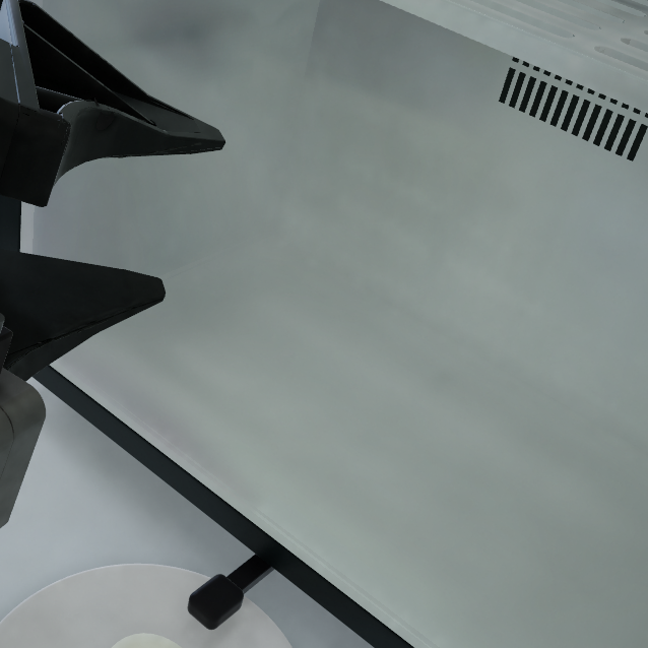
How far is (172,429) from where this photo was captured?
0.505m

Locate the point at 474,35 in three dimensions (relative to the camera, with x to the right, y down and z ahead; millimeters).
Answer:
(57, -109, 357)

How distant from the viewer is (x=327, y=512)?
0.478 m

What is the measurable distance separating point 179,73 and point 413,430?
244mm

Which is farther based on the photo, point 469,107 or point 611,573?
point 469,107

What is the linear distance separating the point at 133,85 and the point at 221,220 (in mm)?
333

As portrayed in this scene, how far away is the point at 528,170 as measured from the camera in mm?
554

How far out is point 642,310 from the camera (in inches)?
21.26

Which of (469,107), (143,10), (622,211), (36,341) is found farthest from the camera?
(469,107)

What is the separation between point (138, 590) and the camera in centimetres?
47.4

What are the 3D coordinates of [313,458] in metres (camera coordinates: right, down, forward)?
(-0.006, 0.073, 0.508)

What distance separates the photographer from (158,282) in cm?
34.9

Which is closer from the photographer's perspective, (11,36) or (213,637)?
(11,36)

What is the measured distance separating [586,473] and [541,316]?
0.328ft

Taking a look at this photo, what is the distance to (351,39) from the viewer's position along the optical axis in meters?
0.597

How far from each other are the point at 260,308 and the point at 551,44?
12.30 inches

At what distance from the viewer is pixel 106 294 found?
327 millimetres

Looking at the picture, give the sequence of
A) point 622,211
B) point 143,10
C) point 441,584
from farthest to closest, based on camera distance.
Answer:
point 622,211, point 143,10, point 441,584

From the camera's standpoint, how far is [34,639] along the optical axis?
1.443 ft

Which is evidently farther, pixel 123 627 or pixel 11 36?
pixel 123 627

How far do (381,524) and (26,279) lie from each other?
0.239 metres

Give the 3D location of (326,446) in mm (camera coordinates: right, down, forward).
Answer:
(1, 68, 518)

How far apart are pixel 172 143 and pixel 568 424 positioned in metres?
0.369
